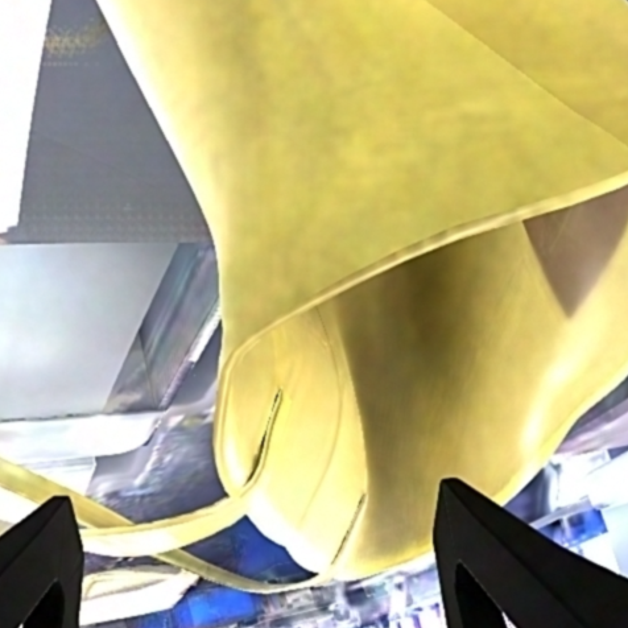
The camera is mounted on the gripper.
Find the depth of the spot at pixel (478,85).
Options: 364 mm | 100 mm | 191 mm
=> 100 mm
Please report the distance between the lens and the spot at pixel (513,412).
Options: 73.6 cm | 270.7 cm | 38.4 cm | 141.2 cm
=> 38.4 cm
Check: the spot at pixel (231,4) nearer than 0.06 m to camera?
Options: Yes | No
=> No
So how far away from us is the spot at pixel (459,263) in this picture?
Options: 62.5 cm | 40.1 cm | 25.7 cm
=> 40.1 cm
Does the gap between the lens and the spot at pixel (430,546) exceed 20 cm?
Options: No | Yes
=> Yes
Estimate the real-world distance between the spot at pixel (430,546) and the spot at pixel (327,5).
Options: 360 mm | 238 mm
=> 360 mm
